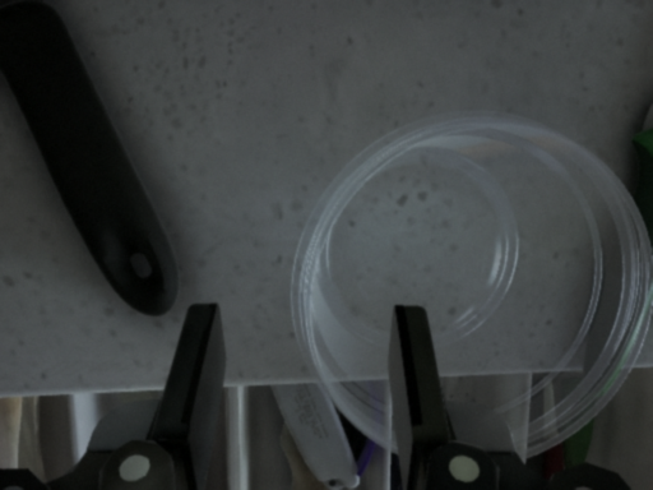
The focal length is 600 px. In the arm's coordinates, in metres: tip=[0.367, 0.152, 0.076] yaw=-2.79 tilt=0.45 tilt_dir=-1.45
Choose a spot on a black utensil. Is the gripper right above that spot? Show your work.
Black utensil: pixel (45, 46)
Spot straight below the gripper: (299, 294)
Gap right in the picture ≈ -0.082 m
Gap up in the picture ≈ 0.074 m
Picture right, in the arm's axes = (cos(yaw), sin(yaw)) = (cos(-2.79), sin(-2.79)) = (-0.939, -0.344)
Picture up, in the arm's axes = (-sin(yaw), cos(yaw)) = (0.344, -0.939)
Move = gap right × picture right + gap up × picture up = -0.082 × (-0.939, -0.344) + 0.074 × (0.344, -0.939) = (0.102, -0.041) m
New position = tip + move = (0.367, 0.152) + (0.102, -0.041) = (0.469, 0.111) m
Distance to move = √(0.102² + (-0.041)²) = 0.110 m
Lined up (within 0.02 m)? 0.110 ≥ 0.02, so no
